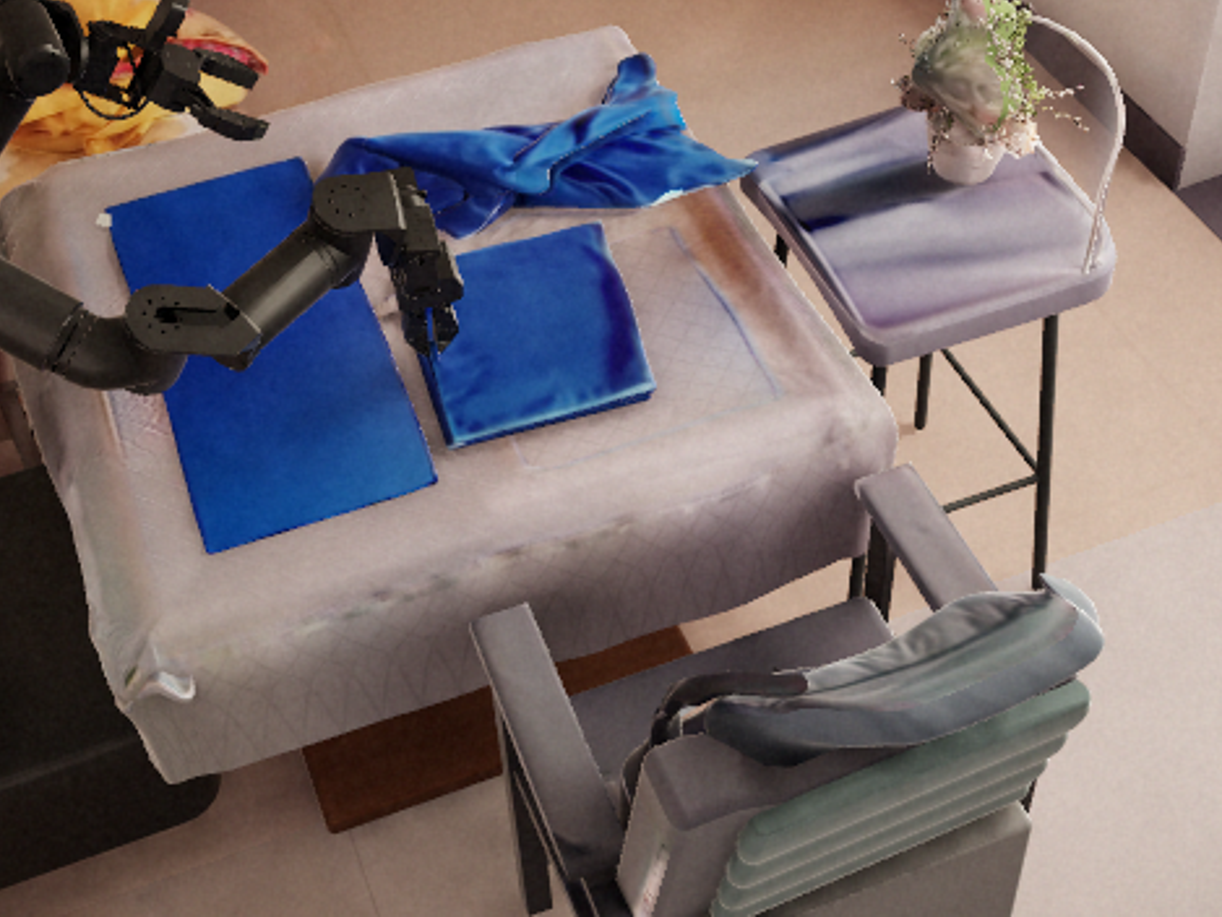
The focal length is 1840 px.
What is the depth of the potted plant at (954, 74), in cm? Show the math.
Real span ~ 16.5 cm
Edges: (901, 85), (1026, 60)
Apparent span = sqrt((1026 - 901)**2 + (85 - 60)**2) = 127 px
Depth = focal length * real span / apparent span = 1840 * 16.5 / 127 = 239.1 cm
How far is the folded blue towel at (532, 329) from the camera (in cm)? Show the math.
Real span ~ 27.5 cm
Edges: (430, 356), (632, 303)
Apparent span = sqrt((632 - 430)**2 + (356 - 303)**2) = 209 px
Depth = focal length * real span / apparent span = 1840 * 27.5 / 209 = 242.1 cm
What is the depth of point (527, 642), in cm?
210.8
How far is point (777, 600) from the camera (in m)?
2.979
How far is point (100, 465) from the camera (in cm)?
226.9
